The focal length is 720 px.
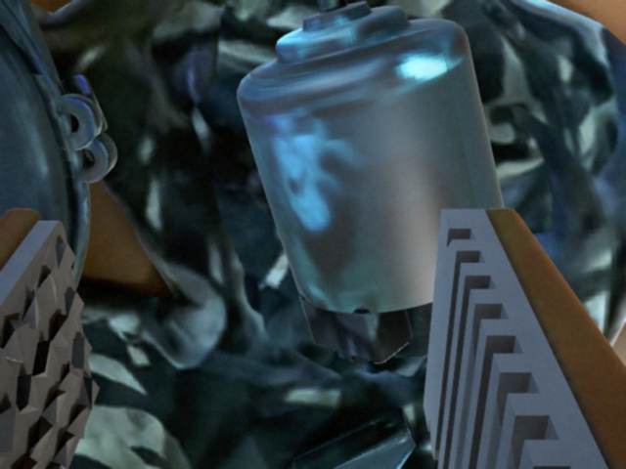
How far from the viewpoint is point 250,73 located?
0.659ft

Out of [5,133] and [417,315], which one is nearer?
[5,133]

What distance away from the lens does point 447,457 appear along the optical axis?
6.6cm

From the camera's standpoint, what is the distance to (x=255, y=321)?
270 mm

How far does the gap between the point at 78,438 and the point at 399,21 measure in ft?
0.48

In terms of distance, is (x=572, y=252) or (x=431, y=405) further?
(x=572, y=252)

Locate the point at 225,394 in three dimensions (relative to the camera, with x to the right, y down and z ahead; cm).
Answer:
(-3.4, 6.2, 28.0)

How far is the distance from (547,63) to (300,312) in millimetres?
118

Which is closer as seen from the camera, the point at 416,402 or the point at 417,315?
the point at 417,315

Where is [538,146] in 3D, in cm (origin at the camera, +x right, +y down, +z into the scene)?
(7.7, -3.0, 24.5)

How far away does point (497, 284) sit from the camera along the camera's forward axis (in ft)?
0.18

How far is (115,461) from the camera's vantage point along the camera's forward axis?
0.29 m

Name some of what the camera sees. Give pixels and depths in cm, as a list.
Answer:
- grey motor [327, 145]: 17.8 cm

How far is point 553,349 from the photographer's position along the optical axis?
0.05m

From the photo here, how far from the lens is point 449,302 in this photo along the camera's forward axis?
6.4 cm

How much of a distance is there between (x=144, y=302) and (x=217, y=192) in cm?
5.6

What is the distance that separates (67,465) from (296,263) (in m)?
0.14

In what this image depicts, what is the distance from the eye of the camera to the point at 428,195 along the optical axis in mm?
183
